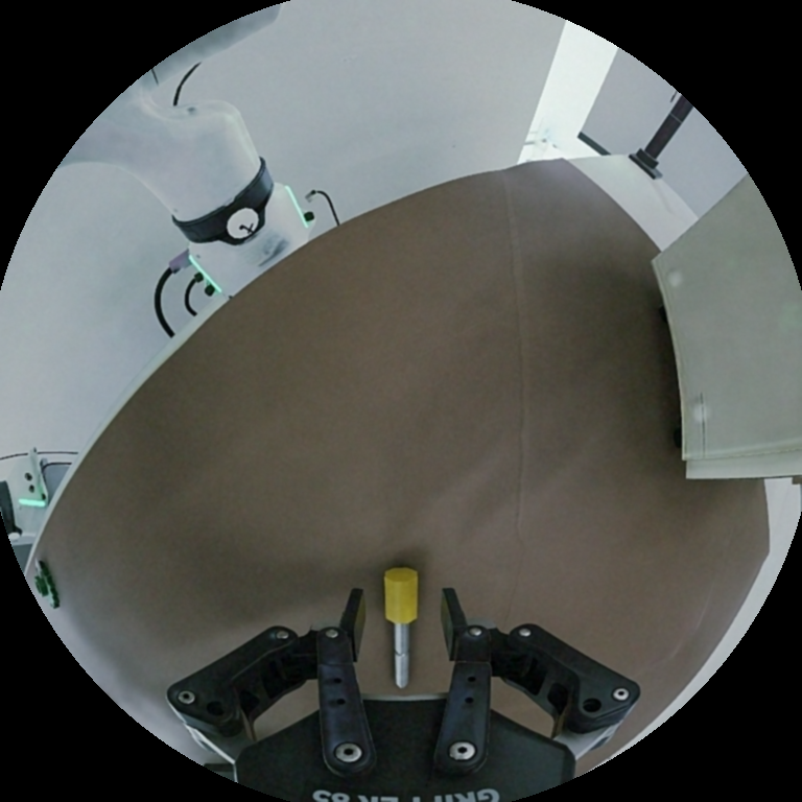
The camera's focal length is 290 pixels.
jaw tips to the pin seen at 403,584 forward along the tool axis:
0.021 metres
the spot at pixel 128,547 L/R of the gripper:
left
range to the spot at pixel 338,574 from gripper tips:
0.062 metres
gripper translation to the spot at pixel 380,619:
0.015 metres left; 0.044 metres down; 0.040 metres forward
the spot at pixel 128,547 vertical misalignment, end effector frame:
0.035 metres down
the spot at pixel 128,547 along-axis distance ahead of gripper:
0.042 metres
